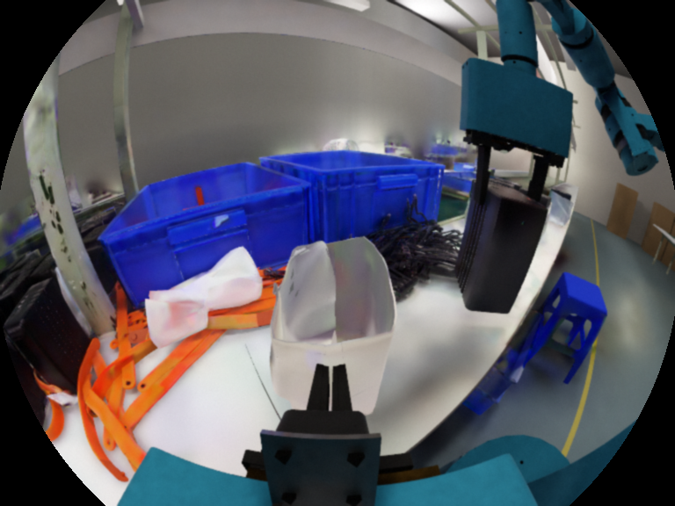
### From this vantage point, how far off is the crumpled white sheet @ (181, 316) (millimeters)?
272 millimeters.

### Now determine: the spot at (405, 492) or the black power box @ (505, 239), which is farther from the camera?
The black power box @ (505, 239).

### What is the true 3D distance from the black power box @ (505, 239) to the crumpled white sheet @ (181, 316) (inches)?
16.4 inches.

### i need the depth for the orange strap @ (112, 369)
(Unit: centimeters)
18.9 centimeters.

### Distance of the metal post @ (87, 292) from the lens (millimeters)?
211 millimeters.

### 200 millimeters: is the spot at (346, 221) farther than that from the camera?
Yes.

